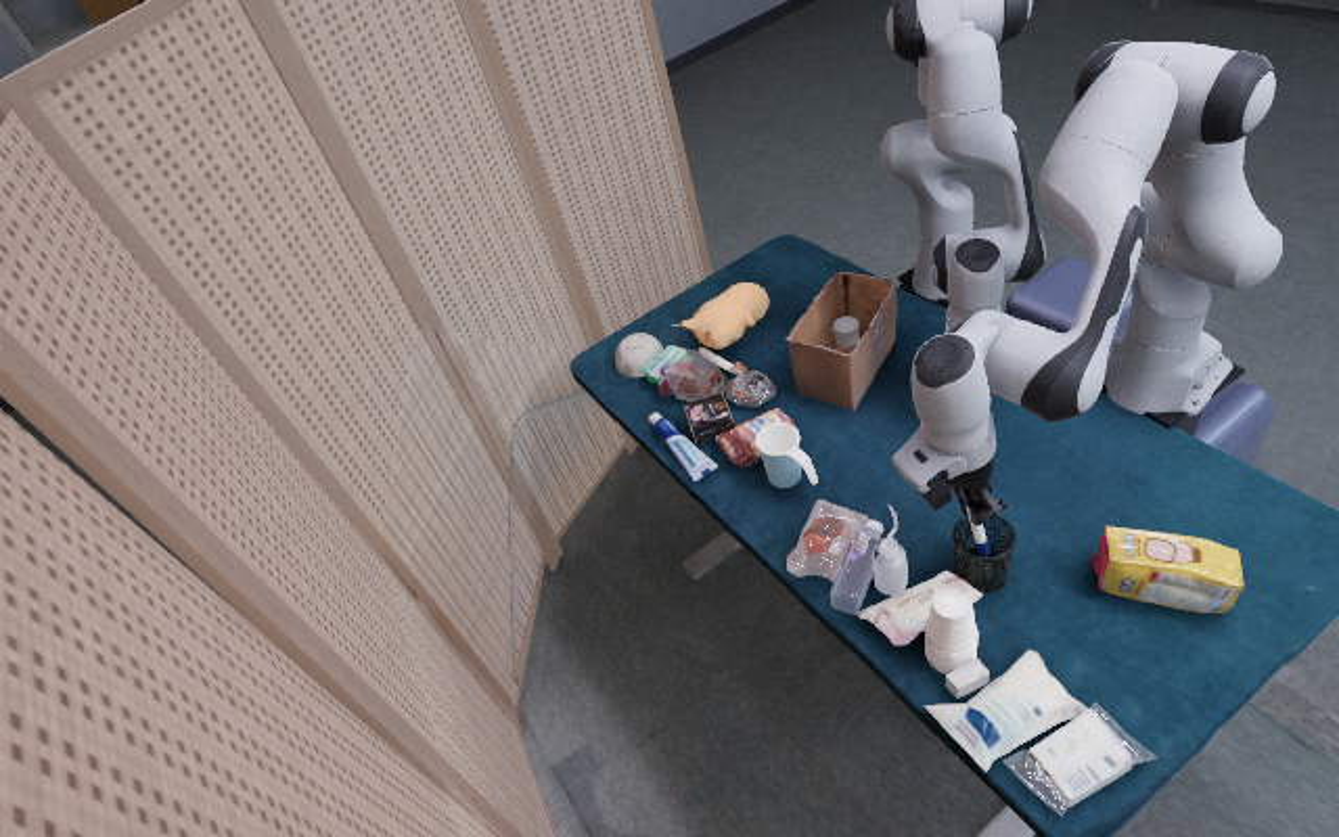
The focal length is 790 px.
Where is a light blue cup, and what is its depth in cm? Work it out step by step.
Location: (777, 436)
Edge pixels: (774, 424), (794, 483)
Size in pixels = √((794 - 774)² + (483 - 424)²) = 62 px
Actual size ≈ 11.7 cm
Depth = focal length · actual size / size in pixels = 790 · 11.7 / 62 = 149.1 cm
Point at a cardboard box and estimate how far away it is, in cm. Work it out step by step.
Location: (877, 302)
Edge pixels: (808, 397), (876, 278)
Size in pixels = √((876 - 808)² + (397 - 278)²) = 137 px
Actual size ≈ 28.2 cm
Depth = focal length · actual size / size in pixels = 790 · 28.2 / 137 = 162.6 cm
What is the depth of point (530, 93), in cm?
192.4
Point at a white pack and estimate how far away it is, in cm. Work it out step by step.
Location: (1105, 745)
Edge pixels: (1031, 789), (1123, 731)
Size in pixels = √((1123 - 1031)² + (789 - 731)²) = 109 px
Actual size ≈ 14.9 cm
Depth = focal length · actual size / size in pixels = 790 · 14.9 / 109 = 108.0 cm
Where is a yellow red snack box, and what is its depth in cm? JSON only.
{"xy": [1218, 566], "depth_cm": 109.3}
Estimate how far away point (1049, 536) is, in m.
1.292
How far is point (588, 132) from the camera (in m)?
2.084
